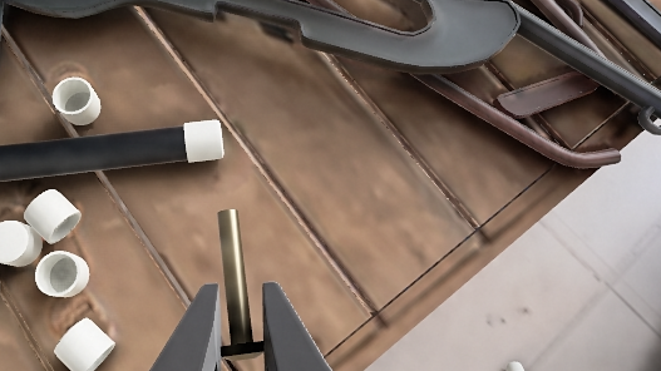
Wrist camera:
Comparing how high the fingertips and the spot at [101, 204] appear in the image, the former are lower.
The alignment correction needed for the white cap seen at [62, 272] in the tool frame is 6.2 cm left and 4.5 cm down.
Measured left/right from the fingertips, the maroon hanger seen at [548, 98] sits 11.8 cm right.
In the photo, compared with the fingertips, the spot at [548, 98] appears higher.
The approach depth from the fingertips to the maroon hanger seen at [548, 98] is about 10.5 cm.
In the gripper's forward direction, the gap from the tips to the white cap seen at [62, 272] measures 6.1 cm.
